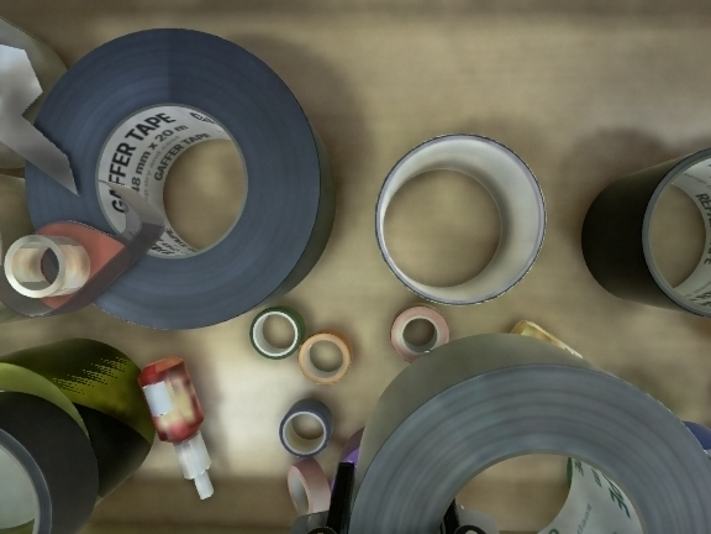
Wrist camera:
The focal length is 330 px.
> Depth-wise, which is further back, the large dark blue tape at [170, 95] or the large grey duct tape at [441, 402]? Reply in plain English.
The large dark blue tape, by depth.
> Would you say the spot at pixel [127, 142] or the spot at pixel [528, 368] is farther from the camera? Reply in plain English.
The spot at pixel [127, 142] is the farther one.
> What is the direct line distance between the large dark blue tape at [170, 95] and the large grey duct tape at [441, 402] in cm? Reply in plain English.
Just about 19.4 cm.
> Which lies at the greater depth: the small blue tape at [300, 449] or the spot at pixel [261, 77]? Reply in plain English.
The small blue tape at [300, 449], by depth.
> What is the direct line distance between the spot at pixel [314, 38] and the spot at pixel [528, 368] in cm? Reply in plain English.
About 23.1 cm, straight-line.
